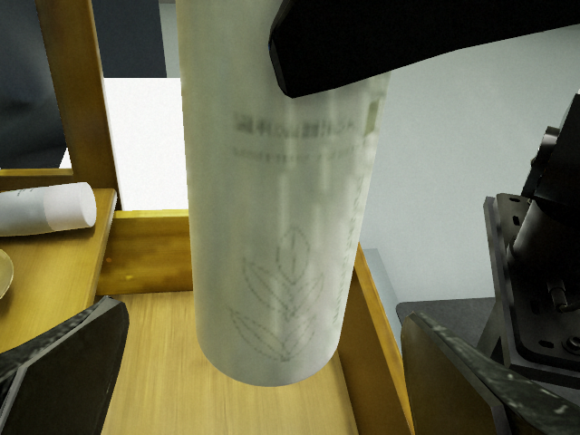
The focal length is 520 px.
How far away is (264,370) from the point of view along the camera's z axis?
14.2cm

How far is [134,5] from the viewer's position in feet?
5.011

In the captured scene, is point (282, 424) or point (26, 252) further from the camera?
point (282, 424)

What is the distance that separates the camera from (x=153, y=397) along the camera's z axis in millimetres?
466

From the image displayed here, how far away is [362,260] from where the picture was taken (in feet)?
1.487

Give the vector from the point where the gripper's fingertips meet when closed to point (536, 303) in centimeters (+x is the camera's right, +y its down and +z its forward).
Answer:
(19.3, 4.2, 25.4)

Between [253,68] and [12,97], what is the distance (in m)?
1.263

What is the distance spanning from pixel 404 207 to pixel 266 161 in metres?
1.587

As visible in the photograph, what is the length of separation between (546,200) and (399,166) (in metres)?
1.486

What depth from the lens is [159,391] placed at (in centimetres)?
47.0

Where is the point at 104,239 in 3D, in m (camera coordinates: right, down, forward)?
(-0.157, 0.019, 0.445)

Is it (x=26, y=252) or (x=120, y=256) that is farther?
(x=120, y=256)

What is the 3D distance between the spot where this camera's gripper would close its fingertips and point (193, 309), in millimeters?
427

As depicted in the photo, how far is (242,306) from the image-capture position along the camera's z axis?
0.422 feet

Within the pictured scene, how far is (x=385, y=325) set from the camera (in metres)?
0.395

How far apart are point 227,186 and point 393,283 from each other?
1306 mm

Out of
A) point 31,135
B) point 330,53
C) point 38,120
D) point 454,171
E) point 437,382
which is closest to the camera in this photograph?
point 330,53

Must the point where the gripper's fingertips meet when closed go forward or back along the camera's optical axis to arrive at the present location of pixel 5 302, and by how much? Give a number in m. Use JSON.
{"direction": "forward", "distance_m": 0.237}

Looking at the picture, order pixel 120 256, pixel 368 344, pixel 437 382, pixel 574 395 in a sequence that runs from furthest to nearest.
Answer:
pixel 574 395, pixel 120 256, pixel 368 344, pixel 437 382

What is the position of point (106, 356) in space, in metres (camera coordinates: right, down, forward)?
(-0.046, 0.035, 0.131)

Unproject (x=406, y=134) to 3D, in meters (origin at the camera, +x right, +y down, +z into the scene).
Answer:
(0.454, -0.323, 2.042)

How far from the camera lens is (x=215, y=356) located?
0.147m

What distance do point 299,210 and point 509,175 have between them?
1.904 meters

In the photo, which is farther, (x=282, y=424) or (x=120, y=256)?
(x=120, y=256)

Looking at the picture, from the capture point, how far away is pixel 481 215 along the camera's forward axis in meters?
1.640

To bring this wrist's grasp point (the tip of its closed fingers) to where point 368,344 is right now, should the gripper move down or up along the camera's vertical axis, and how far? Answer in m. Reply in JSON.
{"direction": "down", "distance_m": 0.077}

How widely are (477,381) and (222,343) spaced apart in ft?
0.227
